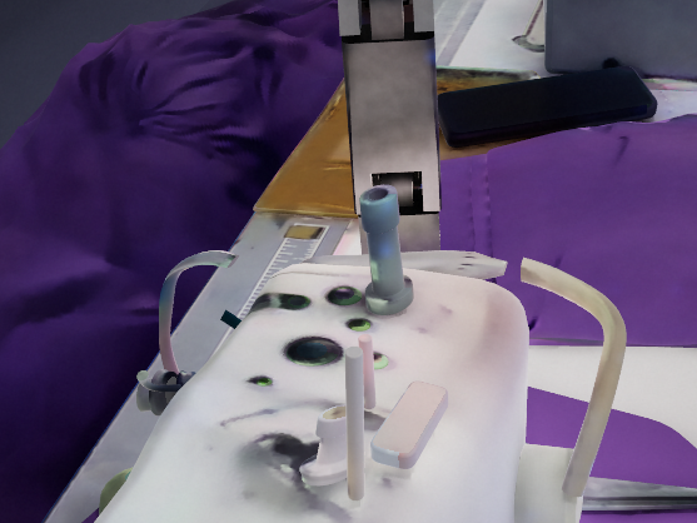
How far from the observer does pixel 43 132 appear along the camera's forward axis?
4.776 feet

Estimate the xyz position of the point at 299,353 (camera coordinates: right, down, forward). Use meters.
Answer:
(-0.015, 0.029, 0.470)

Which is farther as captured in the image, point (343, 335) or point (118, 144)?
point (118, 144)

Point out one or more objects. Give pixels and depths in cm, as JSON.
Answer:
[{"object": "grey cylindrical post", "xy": [384, 237], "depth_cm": 47.9}, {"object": "green handled scissors", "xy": [686, 499], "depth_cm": 71.8}]

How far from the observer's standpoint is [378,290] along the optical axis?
48.9 cm

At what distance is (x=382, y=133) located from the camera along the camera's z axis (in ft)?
1.946

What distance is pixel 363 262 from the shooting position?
565 millimetres

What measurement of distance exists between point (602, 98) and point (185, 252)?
0.414 metres

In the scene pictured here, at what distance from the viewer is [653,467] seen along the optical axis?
2.454ft

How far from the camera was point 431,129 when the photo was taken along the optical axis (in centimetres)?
59.1

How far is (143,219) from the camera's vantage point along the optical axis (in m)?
1.360

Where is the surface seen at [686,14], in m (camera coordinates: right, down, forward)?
(0.256, -0.187, 1.141)

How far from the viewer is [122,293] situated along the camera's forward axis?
127.6 cm

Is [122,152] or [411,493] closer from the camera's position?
[411,493]

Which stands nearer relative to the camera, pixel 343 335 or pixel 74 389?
pixel 343 335

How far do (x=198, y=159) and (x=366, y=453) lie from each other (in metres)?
0.986

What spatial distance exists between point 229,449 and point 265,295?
8.7 cm

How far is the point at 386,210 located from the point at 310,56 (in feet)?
3.473
